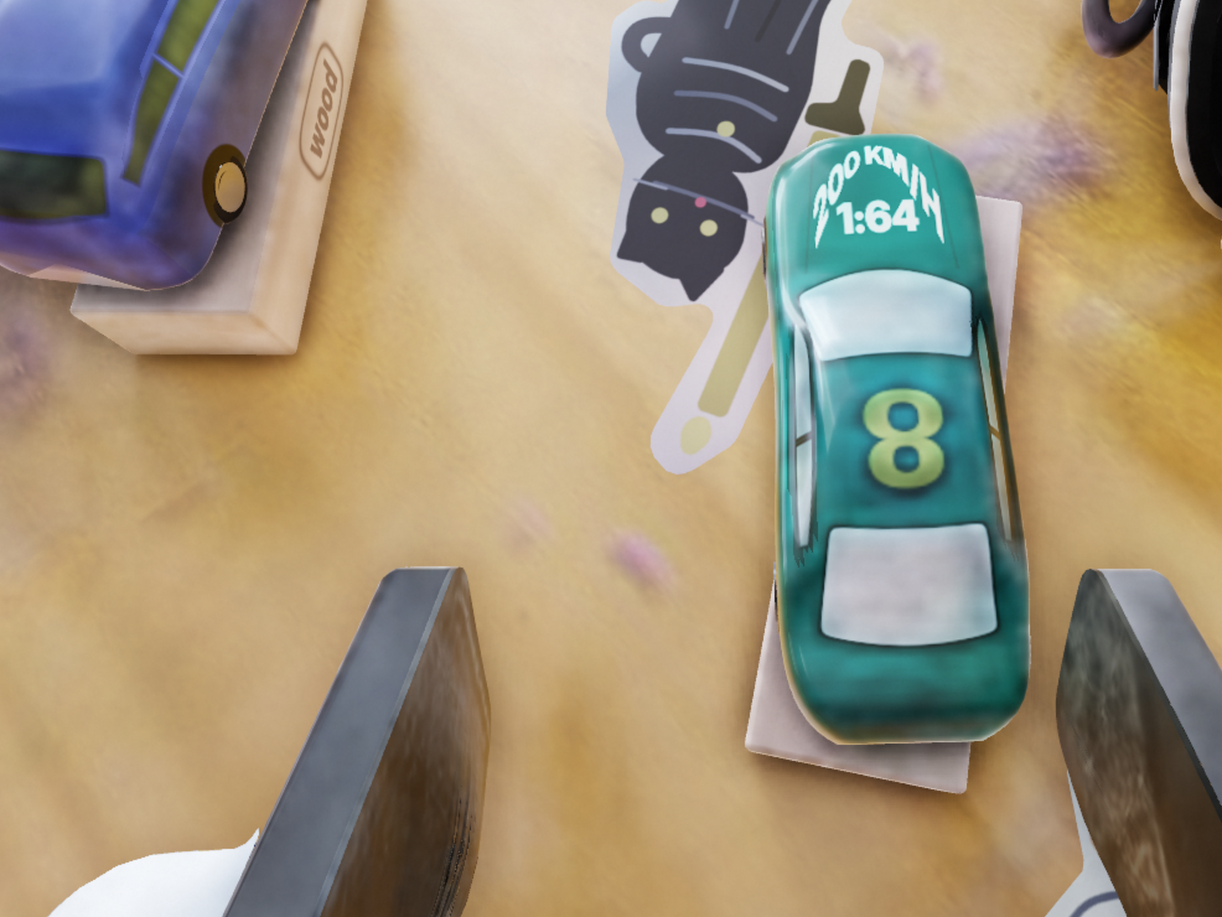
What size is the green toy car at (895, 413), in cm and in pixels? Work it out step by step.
Actual size ≈ 7.0 cm
Endpoints: (885, 134), (907, 743)
Apparent size = sqrt((907 - 885)^2 + (743 - 134)^2) = 609 px
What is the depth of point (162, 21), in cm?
11.9
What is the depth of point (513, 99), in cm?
15.7
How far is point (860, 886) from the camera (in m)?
0.114
